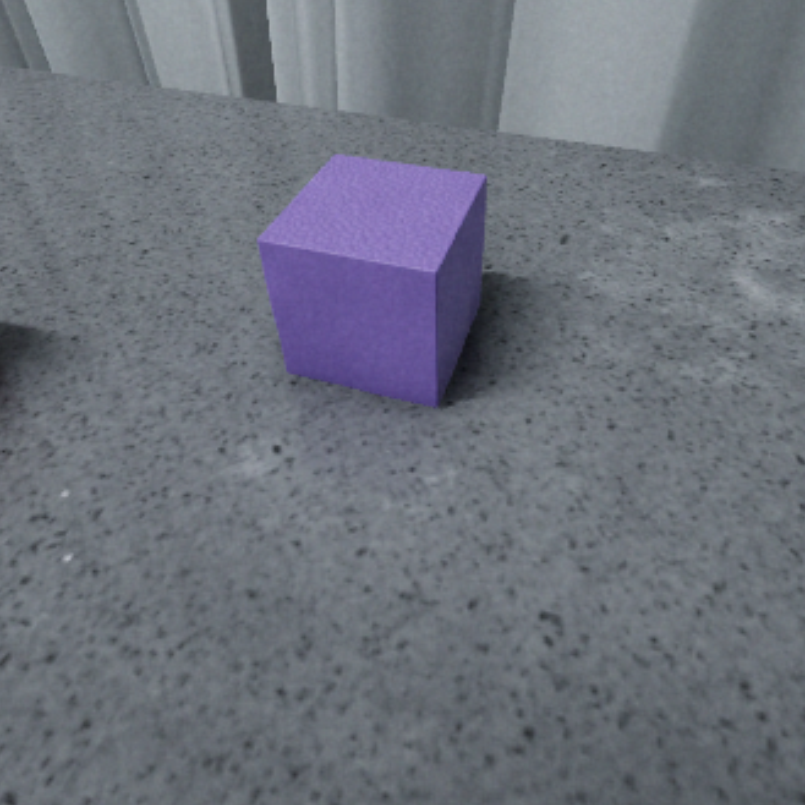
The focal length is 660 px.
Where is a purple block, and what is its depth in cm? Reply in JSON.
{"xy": [395, 255], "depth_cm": 20.2}
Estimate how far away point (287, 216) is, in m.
0.220
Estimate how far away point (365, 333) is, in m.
0.222
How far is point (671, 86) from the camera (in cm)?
36.1
